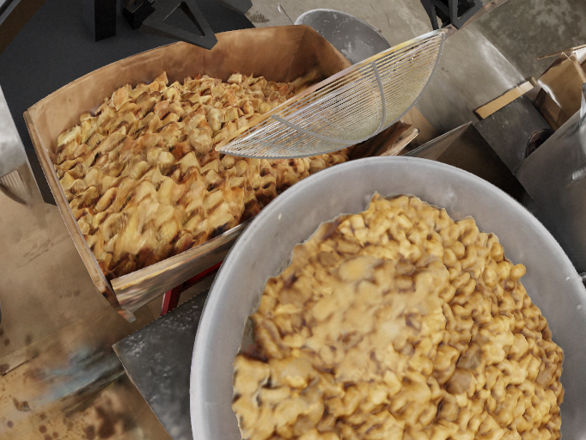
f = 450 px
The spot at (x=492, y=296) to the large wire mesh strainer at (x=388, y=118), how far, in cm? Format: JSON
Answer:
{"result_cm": 35.4}
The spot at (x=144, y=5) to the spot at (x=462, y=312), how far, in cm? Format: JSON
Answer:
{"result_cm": 86.6}
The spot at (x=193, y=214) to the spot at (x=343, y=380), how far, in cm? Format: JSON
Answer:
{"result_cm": 26.9}
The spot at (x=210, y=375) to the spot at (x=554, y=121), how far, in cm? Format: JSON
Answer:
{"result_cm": 109.6}
